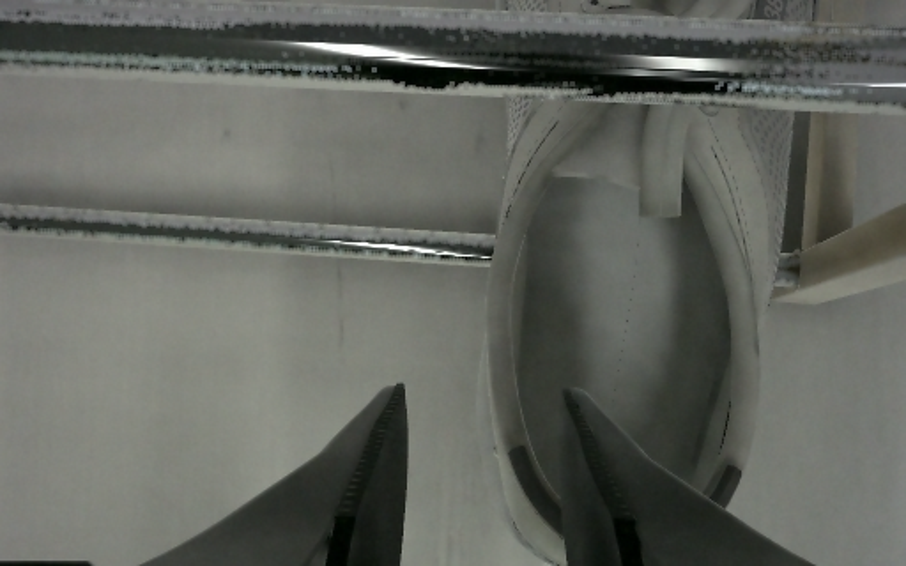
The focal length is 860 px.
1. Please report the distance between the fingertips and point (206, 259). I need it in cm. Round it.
18 cm
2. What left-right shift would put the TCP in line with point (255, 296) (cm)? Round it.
Left: 7 cm
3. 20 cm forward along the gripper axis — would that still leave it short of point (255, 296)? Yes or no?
No
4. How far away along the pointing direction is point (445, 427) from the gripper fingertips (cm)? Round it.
7 cm
